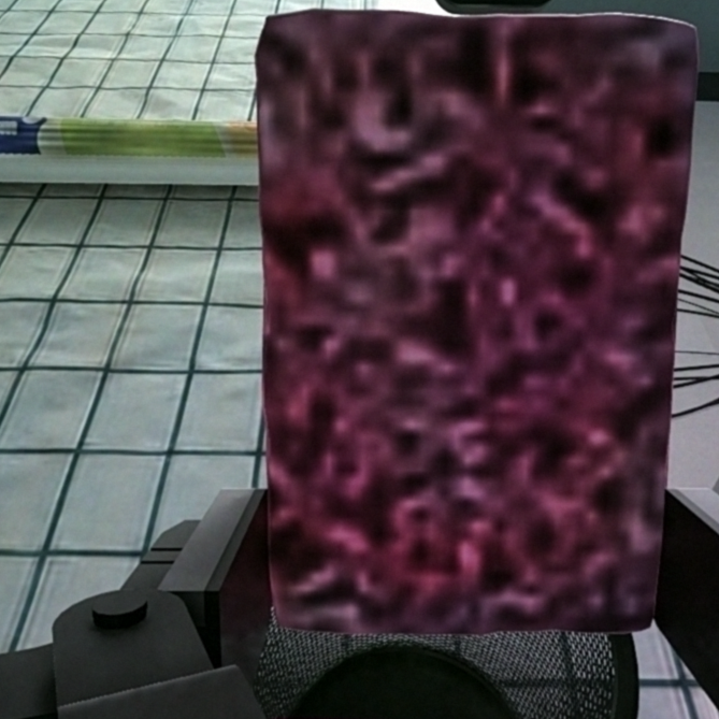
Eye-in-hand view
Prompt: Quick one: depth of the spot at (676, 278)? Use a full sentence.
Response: The z-distance from the camera to the spot at (676, 278) is 10.5 cm.

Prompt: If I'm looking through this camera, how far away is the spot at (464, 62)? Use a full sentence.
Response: Judging by eye, the spot at (464, 62) is 10.1 cm from the camera.

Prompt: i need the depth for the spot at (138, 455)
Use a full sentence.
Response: The distance from the camera to the spot at (138, 455) is 31.6 cm.

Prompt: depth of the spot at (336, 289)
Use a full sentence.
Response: Measured from the camera, the spot at (336, 289) is 10.6 cm away.

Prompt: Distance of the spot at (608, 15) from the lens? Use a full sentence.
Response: The range from the camera to the spot at (608, 15) is 10.0 cm.

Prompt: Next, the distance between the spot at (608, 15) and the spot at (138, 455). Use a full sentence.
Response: Measured in 3D, the distance from the spot at (608, 15) to the spot at (138, 455) is 26.5 cm.

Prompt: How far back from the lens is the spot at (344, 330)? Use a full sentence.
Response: The camera depth at the spot at (344, 330) is 10.7 cm.

